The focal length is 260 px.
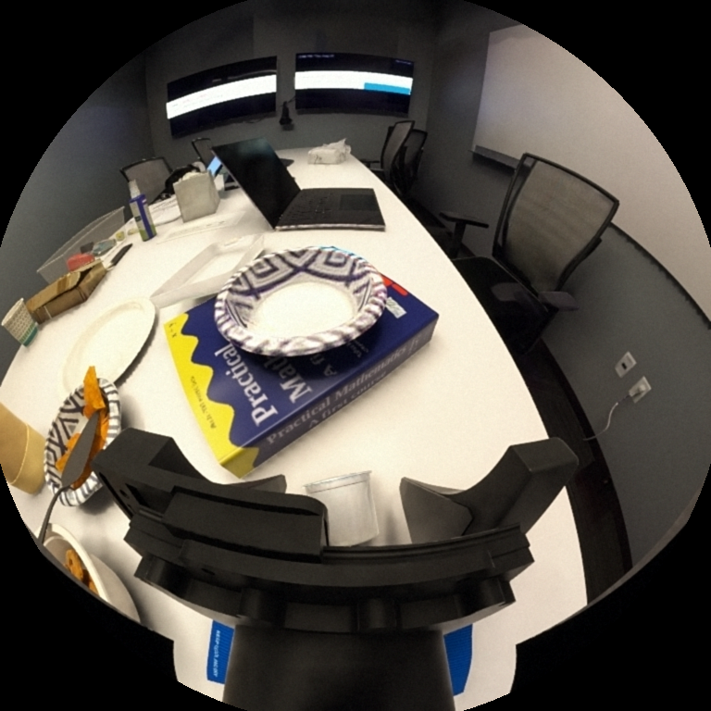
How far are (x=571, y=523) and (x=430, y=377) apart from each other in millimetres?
219

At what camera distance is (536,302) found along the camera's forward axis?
2.900 ft

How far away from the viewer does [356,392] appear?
0.225 metres

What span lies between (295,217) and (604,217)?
105.5cm

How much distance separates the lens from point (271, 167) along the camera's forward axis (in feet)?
1.751

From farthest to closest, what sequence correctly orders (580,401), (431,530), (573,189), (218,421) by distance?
1. (580,401)
2. (573,189)
3. (218,421)
4. (431,530)

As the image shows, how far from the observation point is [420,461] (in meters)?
0.197

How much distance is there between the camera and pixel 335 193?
64.0 centimetres

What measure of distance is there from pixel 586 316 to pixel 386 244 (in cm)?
122.3

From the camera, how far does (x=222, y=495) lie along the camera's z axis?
0.119ft

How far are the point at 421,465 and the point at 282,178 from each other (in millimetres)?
754

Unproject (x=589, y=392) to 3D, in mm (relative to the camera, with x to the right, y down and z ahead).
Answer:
(1211, 189, 925)

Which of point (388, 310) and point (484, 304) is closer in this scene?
point (388, 310)

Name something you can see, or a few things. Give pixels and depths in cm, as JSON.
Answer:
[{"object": "laptop", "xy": [291, 211], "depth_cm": 52.9}, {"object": "chair", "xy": [540, 234], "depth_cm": 80.3}, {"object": "brown cardboard box", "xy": [93, 272], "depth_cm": 36.3}, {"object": "square tissue box", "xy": [194, 186], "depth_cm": 50.7}, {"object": "patterned bowl", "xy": [268, 314], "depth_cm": 23.4}]

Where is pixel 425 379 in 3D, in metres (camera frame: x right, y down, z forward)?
(0.071, 0.024, 0.251)

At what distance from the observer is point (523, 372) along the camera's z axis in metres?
1.190

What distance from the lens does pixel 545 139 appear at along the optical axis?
2.594ft

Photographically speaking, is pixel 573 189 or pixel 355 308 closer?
pixel 355 308
